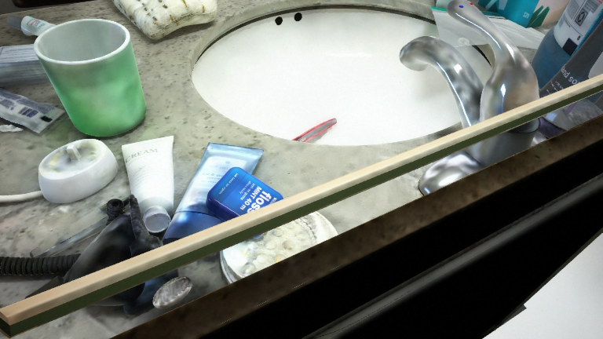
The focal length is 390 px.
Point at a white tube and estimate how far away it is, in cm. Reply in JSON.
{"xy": [151, 182], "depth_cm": 30.9}
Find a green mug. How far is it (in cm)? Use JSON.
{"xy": [69, 49], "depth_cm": 37.0}
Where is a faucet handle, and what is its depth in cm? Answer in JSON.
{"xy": [513, 66], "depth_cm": 31.5}
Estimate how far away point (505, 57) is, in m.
0.319
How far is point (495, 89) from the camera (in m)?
0.326
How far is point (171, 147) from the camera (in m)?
0.363
